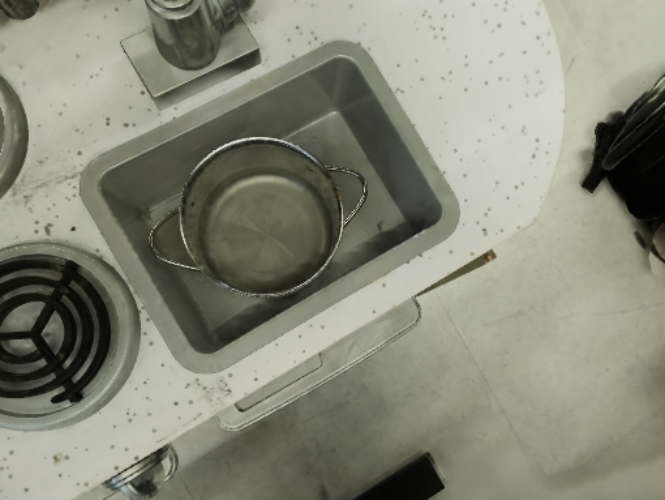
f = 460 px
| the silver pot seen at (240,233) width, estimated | 0.131 m |
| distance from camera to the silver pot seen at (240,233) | 0.422 m |
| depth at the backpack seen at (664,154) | 0.909 m |
